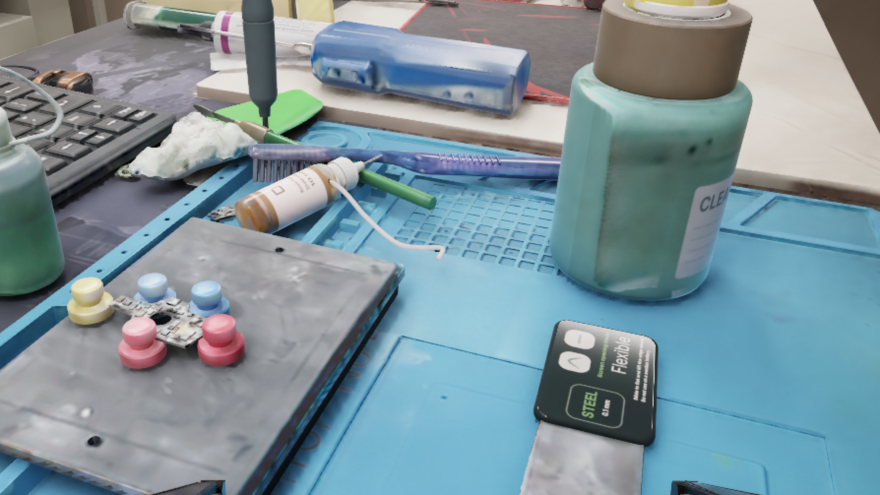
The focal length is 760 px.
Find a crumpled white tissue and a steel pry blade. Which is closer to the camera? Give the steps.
Crumpled white tissue: at (203, 151), depth ≈ 35.8 cm
Steel pry blade: at (586, 425), depth ≈ 22.5 cm
Comparison: 22.5 < 35.8
Closer to the camera: steel pry blade
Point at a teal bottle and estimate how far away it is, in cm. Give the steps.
Pixel: (672, 188)
Edge pixels: (559, 172), (728, 195)
Size in the image = √((728 − 559)² + (195 − 172)²) = 171 px
Physical size ≈ 6.0 cm
Depth = focal length × physical size / size in the image = 760 × 6.0 / 171 = 26.7 cm
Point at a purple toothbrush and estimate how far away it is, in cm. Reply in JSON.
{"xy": [443, 161], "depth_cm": 36.0}
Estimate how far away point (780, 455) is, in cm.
22.2
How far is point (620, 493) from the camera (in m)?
0.20
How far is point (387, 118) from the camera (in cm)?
44.1
